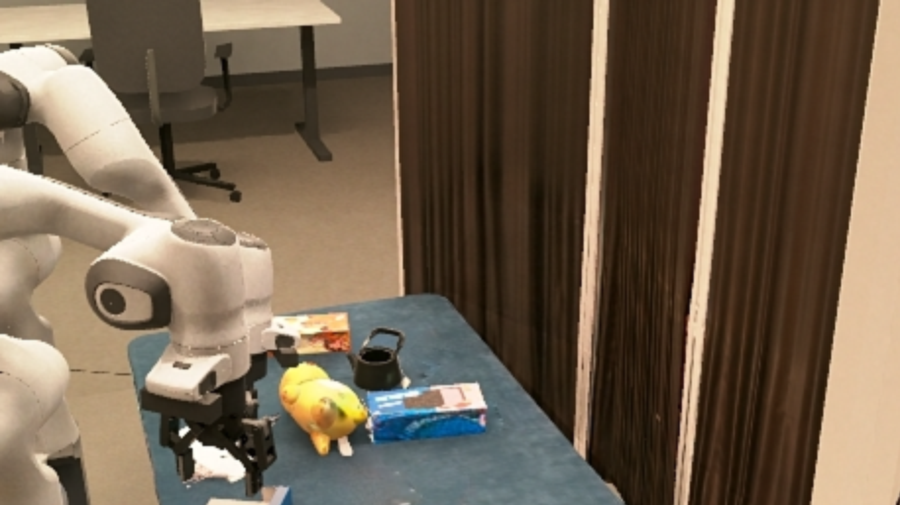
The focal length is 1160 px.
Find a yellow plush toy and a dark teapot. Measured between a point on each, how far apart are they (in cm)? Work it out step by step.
Yellow plush toy: at (325, 405), depth ≈ 201.6 cm
Dark teapot: at (384, 366), depth ≈ 225.7 cm
Gap in the image plane ≈ 9.3 cm
Depth gap = 225.7 - 201.6 = 24.1 cm
Straight-line distance = √(gap in the image plane² + depth gap²) = √(9.3² + 24.1²) = 25.8 cm
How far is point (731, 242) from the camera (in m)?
2.090
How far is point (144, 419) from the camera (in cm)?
216.2
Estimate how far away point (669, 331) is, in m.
2.341
